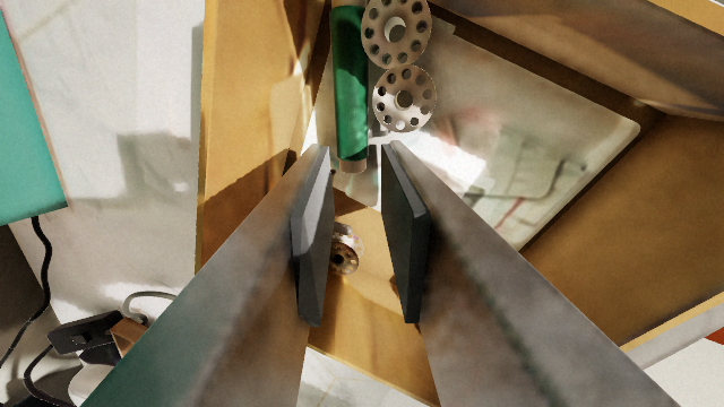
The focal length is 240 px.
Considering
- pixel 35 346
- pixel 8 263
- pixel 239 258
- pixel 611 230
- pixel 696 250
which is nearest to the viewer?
pixel 239 258

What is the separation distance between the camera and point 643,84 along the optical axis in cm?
6.2

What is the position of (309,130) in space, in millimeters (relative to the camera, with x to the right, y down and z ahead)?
(-23, -32, 104)

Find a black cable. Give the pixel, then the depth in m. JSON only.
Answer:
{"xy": [25, 325], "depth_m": 0.190}

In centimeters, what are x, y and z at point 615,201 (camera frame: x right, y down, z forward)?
(8.3, -0.1, 7.9)

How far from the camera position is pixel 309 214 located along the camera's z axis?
47 millimetres

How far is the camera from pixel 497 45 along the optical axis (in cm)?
7.8

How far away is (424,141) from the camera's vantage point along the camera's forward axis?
0.302ft

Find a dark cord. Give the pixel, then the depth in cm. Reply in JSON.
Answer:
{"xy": [128, 313], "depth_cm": 20.0}

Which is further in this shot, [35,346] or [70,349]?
[35,346]

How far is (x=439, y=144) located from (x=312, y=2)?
0.206 feet

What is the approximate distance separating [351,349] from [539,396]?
0.305 feet

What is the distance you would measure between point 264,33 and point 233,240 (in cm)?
5.8

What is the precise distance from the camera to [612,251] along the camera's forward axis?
73 millimetres

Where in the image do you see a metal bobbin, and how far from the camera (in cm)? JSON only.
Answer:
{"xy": [415, 37], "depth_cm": 7.1}

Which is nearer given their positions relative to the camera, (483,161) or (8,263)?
(483,161)

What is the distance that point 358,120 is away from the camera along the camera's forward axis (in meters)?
0.09

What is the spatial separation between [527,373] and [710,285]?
0.231 feet

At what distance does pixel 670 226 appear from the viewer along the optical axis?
62mm

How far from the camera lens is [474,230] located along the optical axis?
0.111 feet

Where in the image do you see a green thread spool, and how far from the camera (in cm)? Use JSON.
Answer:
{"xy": [353, 147], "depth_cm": 8.9}
